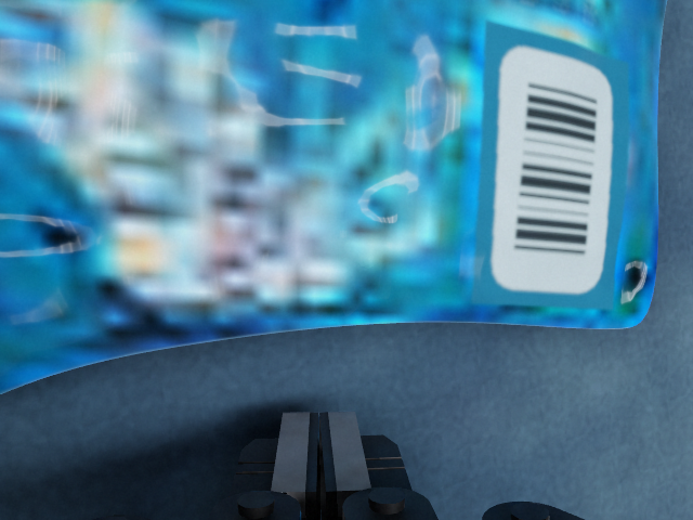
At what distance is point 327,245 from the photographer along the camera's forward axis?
0.450 ft

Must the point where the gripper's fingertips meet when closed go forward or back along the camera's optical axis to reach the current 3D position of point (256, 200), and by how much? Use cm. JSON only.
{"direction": "back", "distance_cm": 2.0}

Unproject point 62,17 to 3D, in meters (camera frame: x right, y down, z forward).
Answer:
(-0.040, -0.034, 0.112)

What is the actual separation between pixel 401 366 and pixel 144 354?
0.056m

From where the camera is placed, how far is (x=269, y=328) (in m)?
0.142

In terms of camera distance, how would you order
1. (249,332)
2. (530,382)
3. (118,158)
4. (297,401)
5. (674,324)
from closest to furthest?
(118,158) → (249,332) → (297,401) → (530,382) → (674,324)

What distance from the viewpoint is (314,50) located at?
0.421 ft

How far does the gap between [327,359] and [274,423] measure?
17 millimetres

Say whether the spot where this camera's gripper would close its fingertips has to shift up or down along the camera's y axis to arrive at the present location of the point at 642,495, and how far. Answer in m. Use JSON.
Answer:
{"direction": "down", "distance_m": 0.021}

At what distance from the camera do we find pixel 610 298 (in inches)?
6.90

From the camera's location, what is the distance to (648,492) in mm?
208

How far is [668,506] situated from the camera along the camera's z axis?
211mm

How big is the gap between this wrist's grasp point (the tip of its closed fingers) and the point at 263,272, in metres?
0.041

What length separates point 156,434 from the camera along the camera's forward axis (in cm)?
15.1

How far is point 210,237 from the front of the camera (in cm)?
12.7

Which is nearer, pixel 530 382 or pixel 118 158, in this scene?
pixel 118 158

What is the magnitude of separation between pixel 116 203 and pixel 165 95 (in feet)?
0.056

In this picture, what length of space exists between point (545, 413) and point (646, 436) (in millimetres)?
35

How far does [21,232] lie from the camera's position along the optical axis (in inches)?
4.53

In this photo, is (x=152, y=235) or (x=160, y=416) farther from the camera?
(x=160, y=416)

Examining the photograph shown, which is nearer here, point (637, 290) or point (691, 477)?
point (637, 290)

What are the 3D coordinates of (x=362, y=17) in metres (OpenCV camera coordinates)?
(0.003, -0.039, 0.131)

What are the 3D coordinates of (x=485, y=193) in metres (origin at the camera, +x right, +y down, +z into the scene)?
(0.026, -0.012, 0.147)

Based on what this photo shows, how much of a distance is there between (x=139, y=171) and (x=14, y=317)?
0.028 meters

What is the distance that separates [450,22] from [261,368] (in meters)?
0.075

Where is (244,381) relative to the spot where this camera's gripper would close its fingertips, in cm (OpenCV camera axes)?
(-1.5, -1.5, 1.2)

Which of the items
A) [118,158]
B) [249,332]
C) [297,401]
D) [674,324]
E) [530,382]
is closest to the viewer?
[118,158]
